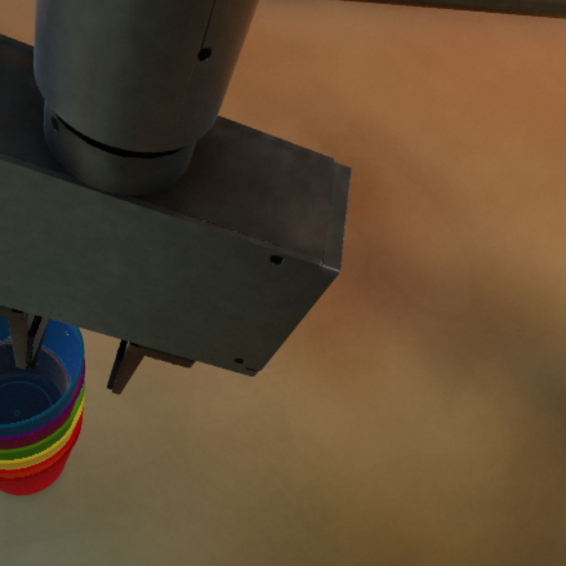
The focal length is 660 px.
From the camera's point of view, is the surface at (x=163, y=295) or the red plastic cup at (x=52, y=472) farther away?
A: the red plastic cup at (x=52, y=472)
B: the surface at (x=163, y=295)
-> A
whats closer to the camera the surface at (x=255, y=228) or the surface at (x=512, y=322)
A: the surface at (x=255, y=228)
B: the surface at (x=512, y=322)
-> A
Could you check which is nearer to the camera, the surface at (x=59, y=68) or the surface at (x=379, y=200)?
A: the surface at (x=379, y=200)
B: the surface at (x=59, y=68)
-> B
